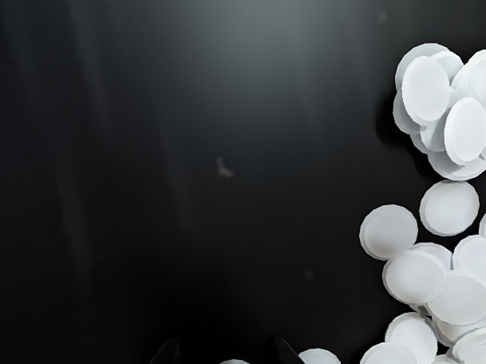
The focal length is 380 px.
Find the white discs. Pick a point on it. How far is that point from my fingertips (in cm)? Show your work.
Where the fingertips would meet: at (225, 355), depth ≈ 10.7 cm
White discs: at (465, 135), depth ≈ 8.9 cm
Forward = object depth - fingertip depth = 8.9 - 10.7 = -1.8 cm
Right of the fingertips ≈ 5.6 cm
Down from the fingertips ≈ -5.8 cm
Total distance = √(forward² + right² + down²) = √((-1.8)² + 5.6² + (-5.8)²) = 8.3 cm
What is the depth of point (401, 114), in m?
0.09
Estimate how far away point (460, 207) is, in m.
0.10
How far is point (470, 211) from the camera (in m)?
0.10
